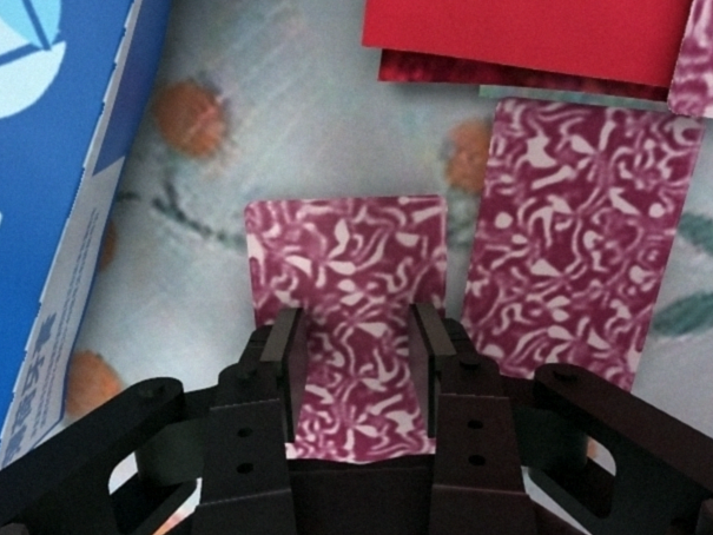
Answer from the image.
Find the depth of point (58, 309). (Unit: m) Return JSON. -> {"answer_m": 0.13}
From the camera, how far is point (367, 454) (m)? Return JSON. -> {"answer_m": 0.17}
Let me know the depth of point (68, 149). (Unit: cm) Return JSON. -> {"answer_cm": 11}
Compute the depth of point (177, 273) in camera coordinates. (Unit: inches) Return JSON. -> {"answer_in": 6}
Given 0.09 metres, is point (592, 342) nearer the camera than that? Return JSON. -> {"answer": false}
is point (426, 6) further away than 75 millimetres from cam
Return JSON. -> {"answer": true}
